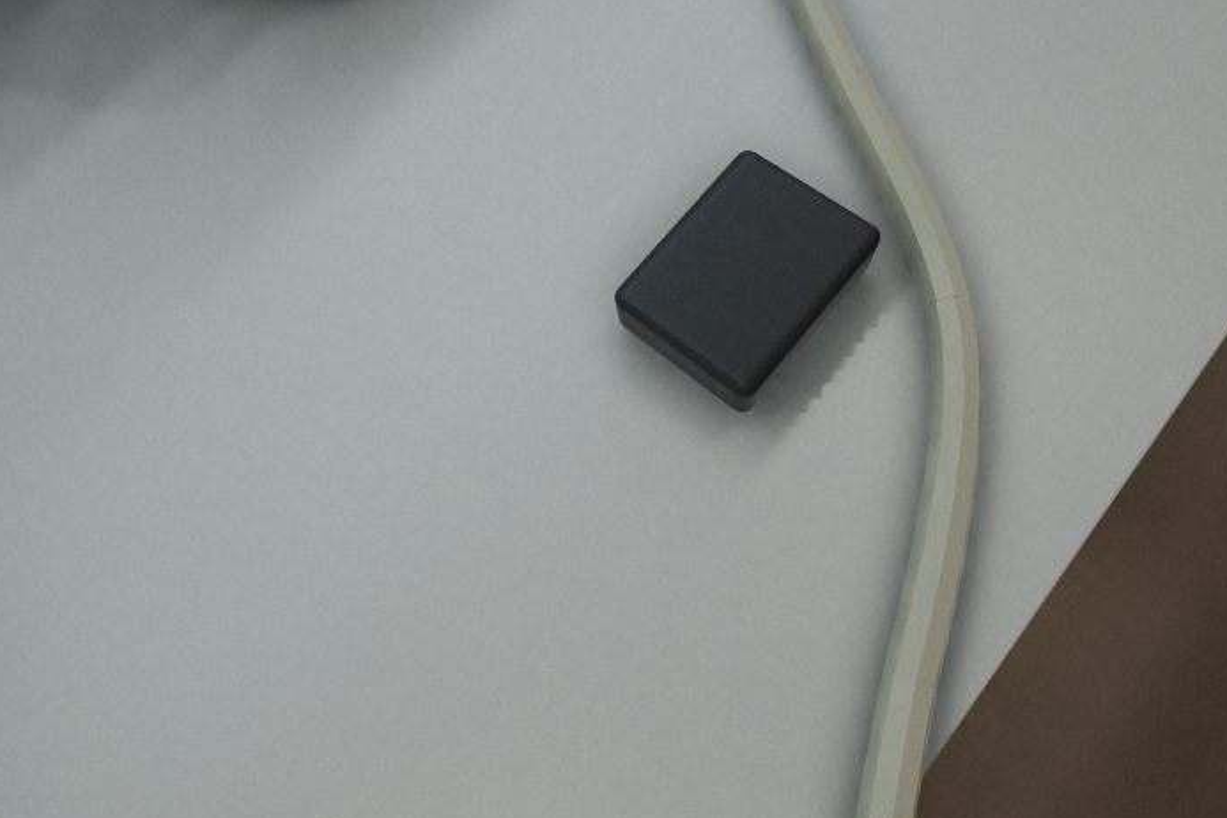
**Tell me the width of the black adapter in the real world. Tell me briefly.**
Somewhere near 4.9 cm.

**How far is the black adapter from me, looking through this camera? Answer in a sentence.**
It's about 17.1 cm away.

